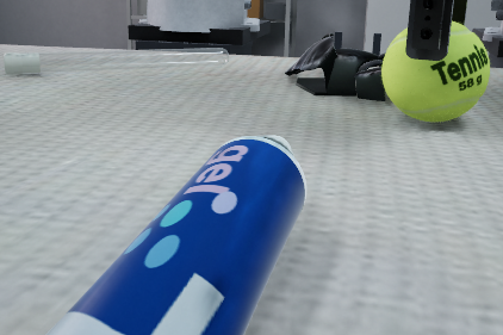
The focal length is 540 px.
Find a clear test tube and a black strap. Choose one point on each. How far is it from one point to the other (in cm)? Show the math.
Clear test tube: pixel (57, 66), depth ≈ 48.5 cm
Black strap: pixel (347, 72), depth ≈ 40.4 cm
Gap in the image plane ≈ 24.4 cm
Depth gap = 48.5 - 40.4 = 8.1 cm
Straight-line distance = √(gap in the image plane² + depth gap²) = √(24.4² + 8.1²) = 25.7 cm
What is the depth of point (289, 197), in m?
0.161
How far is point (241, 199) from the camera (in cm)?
14.2
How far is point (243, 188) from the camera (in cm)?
14.7
